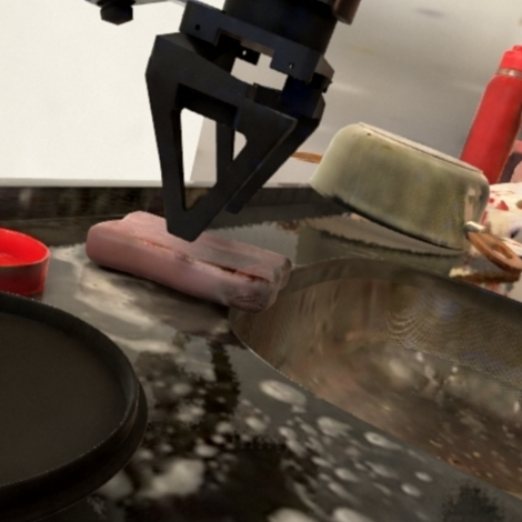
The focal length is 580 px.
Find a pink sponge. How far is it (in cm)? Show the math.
Pixel: (223, 262)
Endpoints: (90, 229), (280, 288)
Apparent size = sqrt((280 - 90)^2 + (288 - 229)^2) = 199 px
True size ≈ 10.8 cm
Distance from the camera = focal length * true size / apparent size = 580 * 10.8 / 199 = 31.5 cm
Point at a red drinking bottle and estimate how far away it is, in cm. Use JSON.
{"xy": [490, 132], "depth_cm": 99.3}
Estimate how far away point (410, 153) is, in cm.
63.7
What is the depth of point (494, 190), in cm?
93.6
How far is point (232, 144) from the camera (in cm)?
37.4
